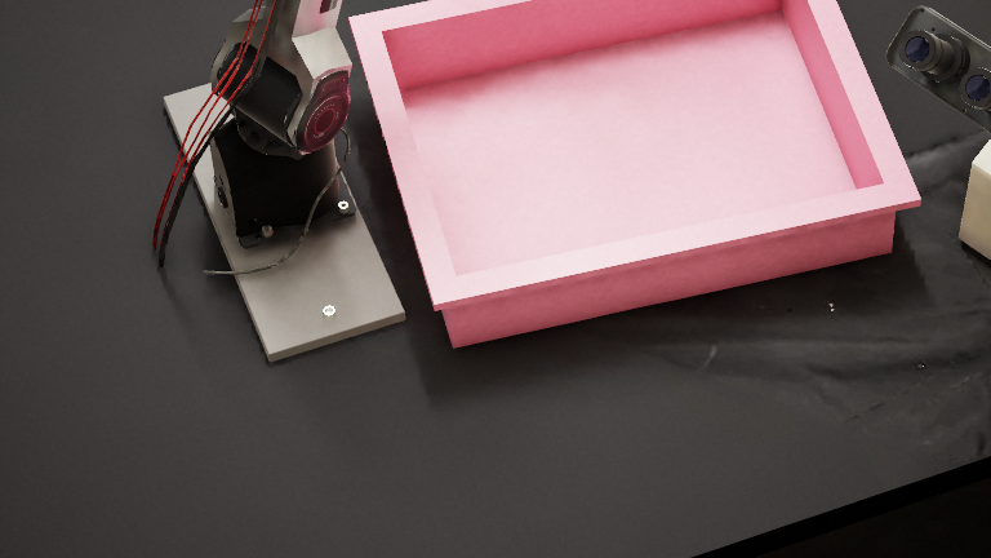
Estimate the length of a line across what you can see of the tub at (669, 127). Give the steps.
Actual size ≈ 37.9 cm
Opposite edges: (396, 183), (870, 80)
Apparent size = sqrt((870 - 396)^2 + (183 - 80)^2) = 485 px
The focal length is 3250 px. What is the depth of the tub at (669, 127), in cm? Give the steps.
Distance = focal length * actual size / apparent size = 3250 * 37.9 / 485 = 254.0 cm
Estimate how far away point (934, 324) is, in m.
2.477
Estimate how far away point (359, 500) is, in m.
2.396
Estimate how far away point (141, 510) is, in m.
2.398
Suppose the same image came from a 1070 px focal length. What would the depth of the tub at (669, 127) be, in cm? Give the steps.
Distance = focal length * actual size / apparent size = 1070 * 37.9 / 485 = 83.6 cm
